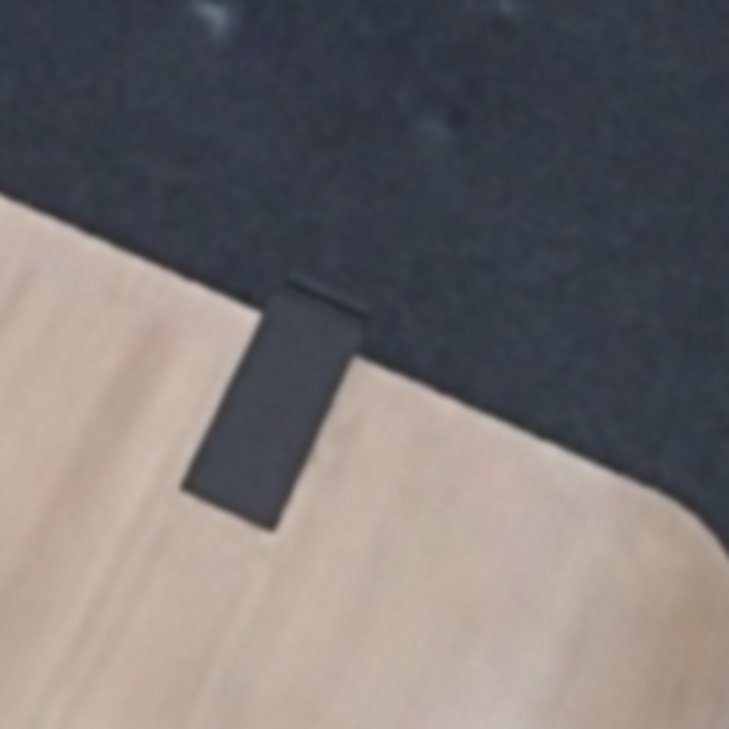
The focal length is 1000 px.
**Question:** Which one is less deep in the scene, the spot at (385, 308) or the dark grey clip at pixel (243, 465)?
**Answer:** dark grey clip at pixel (243, 465)

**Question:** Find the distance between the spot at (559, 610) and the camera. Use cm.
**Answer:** 20.3

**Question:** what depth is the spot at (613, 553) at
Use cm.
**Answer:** 20.9

